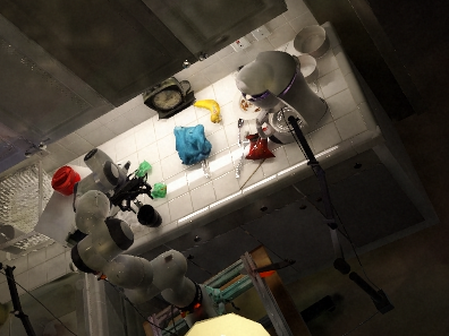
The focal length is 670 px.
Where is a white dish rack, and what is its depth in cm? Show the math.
Position in the image: (24, 198)
Opposite edges: (22, 167), (22, 255)
Size in the image = 255 - 167 = 88 px
Physical size ~ 42.6 cm
Depth = focal length * physical size / size in the image = 670 * 42.6 / 88 = 324.3 cm
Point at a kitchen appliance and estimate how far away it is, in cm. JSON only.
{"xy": [282, 83], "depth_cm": 241.4}
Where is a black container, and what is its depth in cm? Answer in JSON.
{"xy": [150, 214], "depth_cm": 286.3}
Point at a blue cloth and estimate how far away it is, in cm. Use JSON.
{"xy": [192, 143], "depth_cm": 291.1}
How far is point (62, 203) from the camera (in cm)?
294.2
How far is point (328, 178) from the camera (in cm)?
265.5
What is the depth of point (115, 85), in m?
2.522
